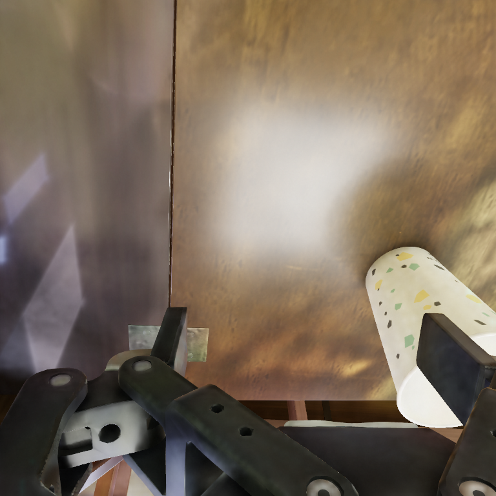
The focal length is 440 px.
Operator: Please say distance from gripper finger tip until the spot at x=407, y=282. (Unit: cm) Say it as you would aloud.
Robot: sixteen centimetres
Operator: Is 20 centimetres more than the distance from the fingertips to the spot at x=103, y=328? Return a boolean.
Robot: false
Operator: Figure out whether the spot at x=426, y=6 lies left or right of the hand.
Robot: right
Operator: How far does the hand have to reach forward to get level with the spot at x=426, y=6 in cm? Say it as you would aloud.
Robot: twelve centimetres
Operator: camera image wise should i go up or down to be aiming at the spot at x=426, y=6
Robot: up
